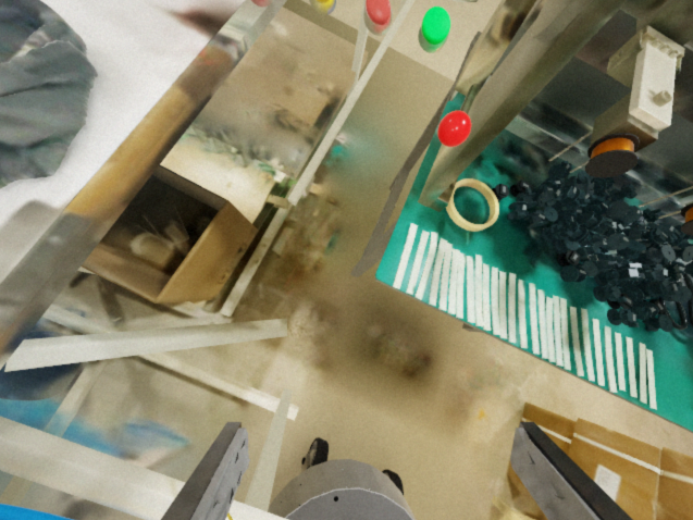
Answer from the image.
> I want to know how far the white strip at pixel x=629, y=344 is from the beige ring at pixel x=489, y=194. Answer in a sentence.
It's about 37.6 centimetres.
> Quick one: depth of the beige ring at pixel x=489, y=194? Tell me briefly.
Somewhere near 45.0 centimetres.
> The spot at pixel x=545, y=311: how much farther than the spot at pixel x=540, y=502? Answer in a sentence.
It's 35.6 centimetres deeper.
